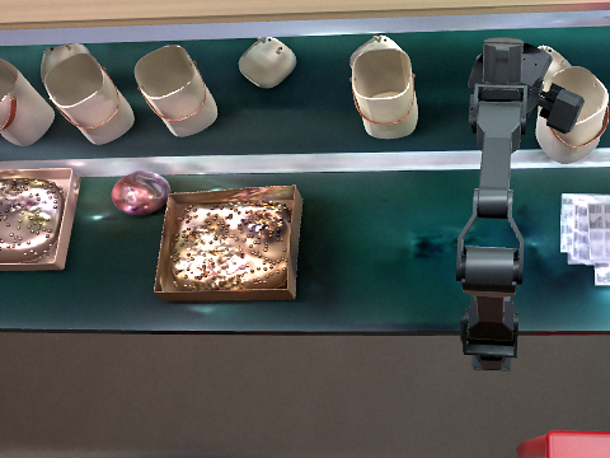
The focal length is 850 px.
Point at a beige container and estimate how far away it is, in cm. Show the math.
Pixel: (380, 107)
Opposite edges: (378, 48), (388, 138)
Apparent size = √((388 - 378)² + (138 - 48)²) = 91 px
Actual size ≈ 16.9 cm
Depth = focal length × actual size / apparent size = 850 × 16.9 / 91 = 157.9 cm
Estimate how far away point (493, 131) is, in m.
1.169
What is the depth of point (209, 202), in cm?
154.5
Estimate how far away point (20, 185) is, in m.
1.586
